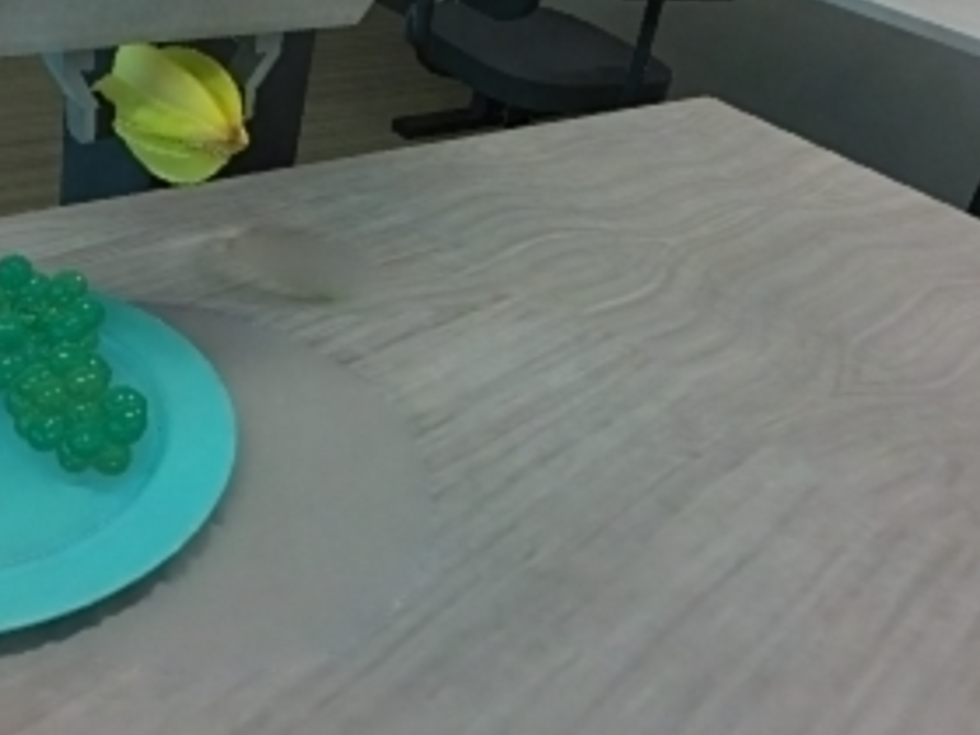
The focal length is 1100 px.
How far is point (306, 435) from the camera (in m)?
0.53
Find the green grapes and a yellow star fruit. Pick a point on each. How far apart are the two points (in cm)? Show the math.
Green grapes: at (54, 411), depth ≈ 45.0 cm
Yellow star fruit: at (194, 99), depth ≈ 46.3 cm
Difference in the image plane ≈ 14.1 cm
Depth difference = 46.3 - 45.0 = 1.3 cm
Distance = √(difference in the image plane² + depth difference²) = √(14.1² + 1.3²) = 14.2 cm
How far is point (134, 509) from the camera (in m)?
0.45
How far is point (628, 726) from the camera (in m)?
0.41
